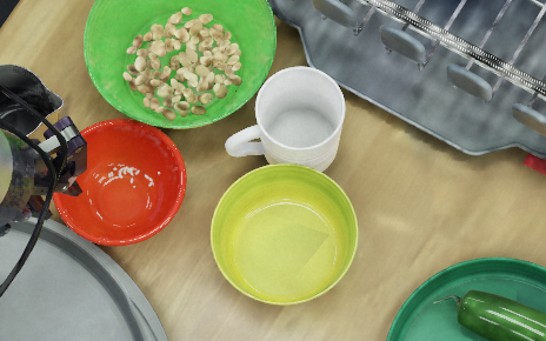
[request] Give the depth of the yellow bowl at (314, 236) relative to the camera. Reply in plain English.
[reply] Maybe 1.89 m.
[request] Give the depth of pixel (524, 154) relative to the camera. Reply in plain English.
[reply] Maybe 1.92 m.
[request] Give the depth of pixel (294, 93) relative to the camera. Reply in plain English.
[reply] Maybe 1.90 m.
[request] Give the depth of pixel (413, 44) relative to the camera. Reply in plain English.
[reply] Maybe 1.80 m.
[request] Give the depth of pixel (459, 45) relative to the camera. Reply in plain English.
[reply] Maybe 1.86 m.
[request] Give the depth of pixel (104, 39) relative to the camera. Reply in plain English.
[reply] Maybe 1.91 m.
[request] Depth of pixel (508, 116) from the viewer? Reply in plain English.
[reply] 1.90 m.
